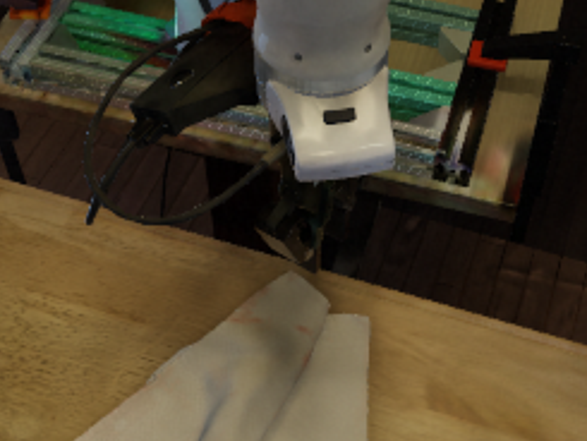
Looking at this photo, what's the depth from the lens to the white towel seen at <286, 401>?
about 32.2 inches
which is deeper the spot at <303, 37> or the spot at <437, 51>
the spot at <437, 51>
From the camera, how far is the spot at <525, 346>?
about 33.3 inches
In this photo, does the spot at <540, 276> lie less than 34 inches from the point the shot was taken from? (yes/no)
no
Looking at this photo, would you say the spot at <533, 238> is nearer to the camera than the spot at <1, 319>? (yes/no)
no
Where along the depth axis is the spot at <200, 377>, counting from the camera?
about 32.7 inches
